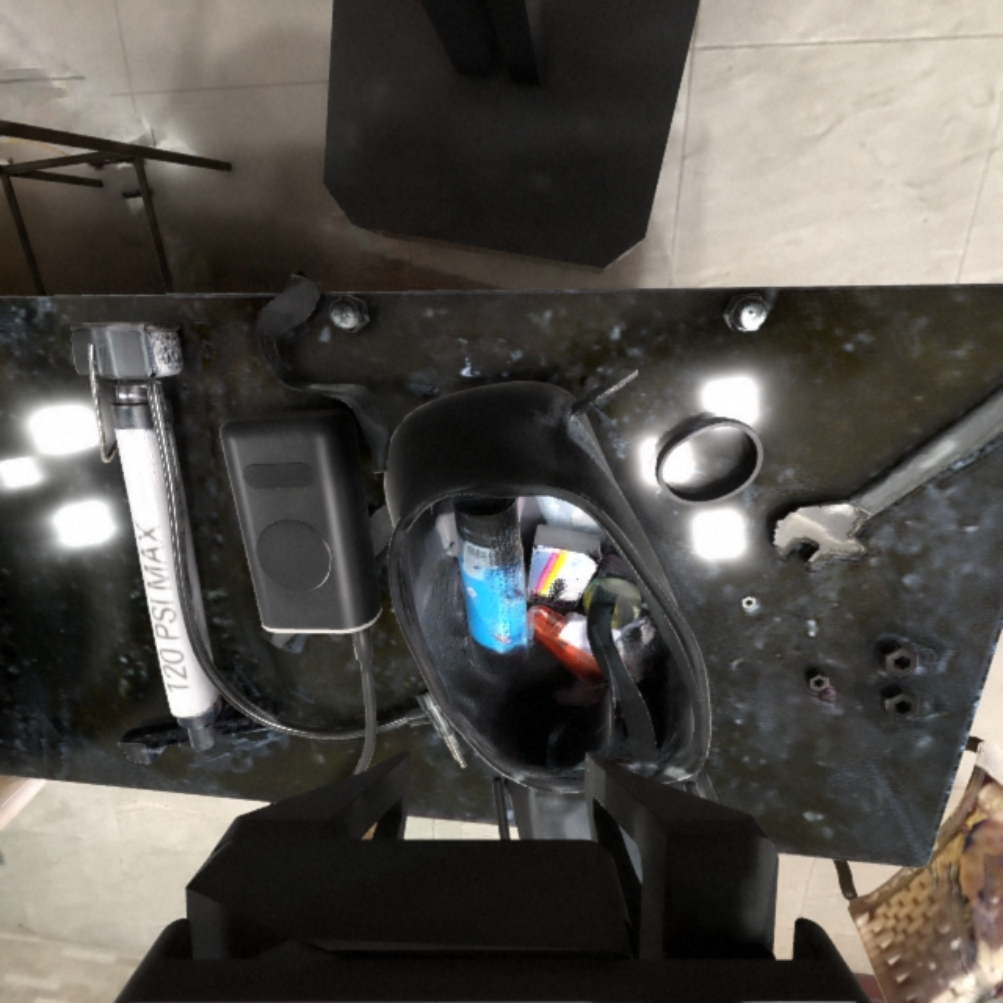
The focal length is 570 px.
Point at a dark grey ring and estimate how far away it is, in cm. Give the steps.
Pixel: (720, 492)
Edges: (662, 490), (755, 434)
Apparent span = sqrt((755 - 662)^2 + (490 - 434)^2) = 109 px
Real span ≈ 5.9 cm
Depth = focal length * real span / apparent span = 570 * 5.9 / 109 = 30.9 cm
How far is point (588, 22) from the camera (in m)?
0.931
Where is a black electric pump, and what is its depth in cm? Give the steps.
Pixel: (286, 513)
Edges: (257, 604), (377, 577)
Apparent span = sqrt((377 - 257)^2 + (604 - 577)^2) = 123 px
Real span ≈ 7.8 cm
Depth = focal length * real span / apparent span = 570 * 7.8 / 123 = 36.1 cm
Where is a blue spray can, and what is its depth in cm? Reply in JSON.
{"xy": [480, 533], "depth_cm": 27.7}
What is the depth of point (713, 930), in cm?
10.3
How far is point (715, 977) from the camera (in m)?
0.075
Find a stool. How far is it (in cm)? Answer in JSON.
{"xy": [39, 135], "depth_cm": 87.5}
